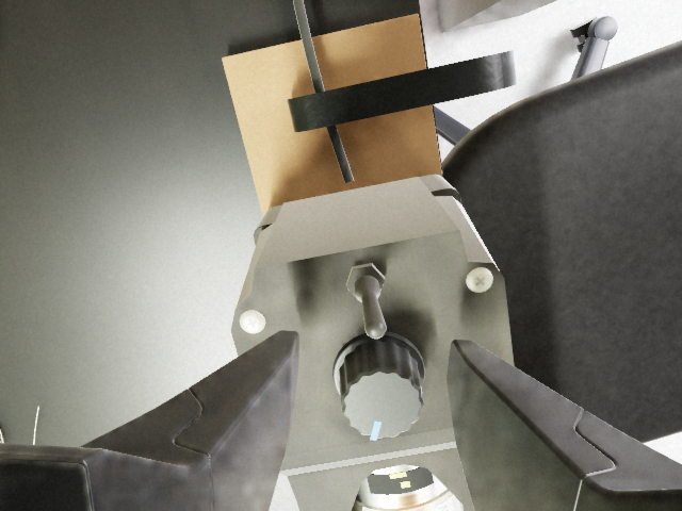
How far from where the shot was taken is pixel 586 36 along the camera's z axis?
0.893m

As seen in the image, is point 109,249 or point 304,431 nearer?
point 304,431

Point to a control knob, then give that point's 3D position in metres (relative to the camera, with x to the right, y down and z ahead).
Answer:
[384,399], at (0.009, 0.031, 0.109)

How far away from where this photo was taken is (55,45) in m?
0.201

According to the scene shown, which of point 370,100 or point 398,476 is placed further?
point 370,100

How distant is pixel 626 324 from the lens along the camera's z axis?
608 mm

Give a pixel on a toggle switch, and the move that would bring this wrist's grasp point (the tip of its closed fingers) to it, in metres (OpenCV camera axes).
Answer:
(363, 286), offset (-0.002, -0.016, -0.001)

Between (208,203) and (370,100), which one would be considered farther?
(208,203)

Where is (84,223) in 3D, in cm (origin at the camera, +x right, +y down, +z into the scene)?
(-11.2, -1.4, 22.3)

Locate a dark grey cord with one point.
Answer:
(299,5)

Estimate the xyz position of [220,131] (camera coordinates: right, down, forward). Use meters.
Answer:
(-0.050, -0.051, 0.211)

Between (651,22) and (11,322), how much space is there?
1.088m

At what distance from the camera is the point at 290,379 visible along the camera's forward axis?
0.095m

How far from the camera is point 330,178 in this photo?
0.685 ft

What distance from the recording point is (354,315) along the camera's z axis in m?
0.118

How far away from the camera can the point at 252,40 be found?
0.200 m

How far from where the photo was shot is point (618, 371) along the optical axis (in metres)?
0.627

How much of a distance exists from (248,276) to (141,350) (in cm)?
13.3

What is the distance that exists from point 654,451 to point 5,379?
275mm

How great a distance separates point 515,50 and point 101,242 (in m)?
0.910
